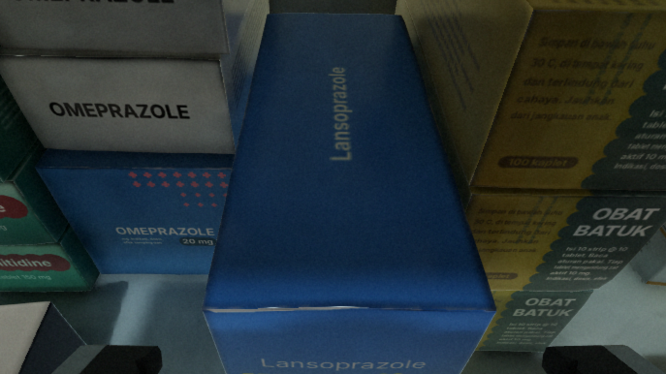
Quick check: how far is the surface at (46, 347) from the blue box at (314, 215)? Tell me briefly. They're about 12.9 centimeters apart.
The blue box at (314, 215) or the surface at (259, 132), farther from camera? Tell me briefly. That's the surface at (259, 132).
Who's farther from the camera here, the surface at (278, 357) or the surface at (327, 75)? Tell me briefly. The surface at (327, 75) sits farther back.
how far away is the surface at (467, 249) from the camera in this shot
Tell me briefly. Looks like 12.4 centimeters.
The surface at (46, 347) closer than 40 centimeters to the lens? yes
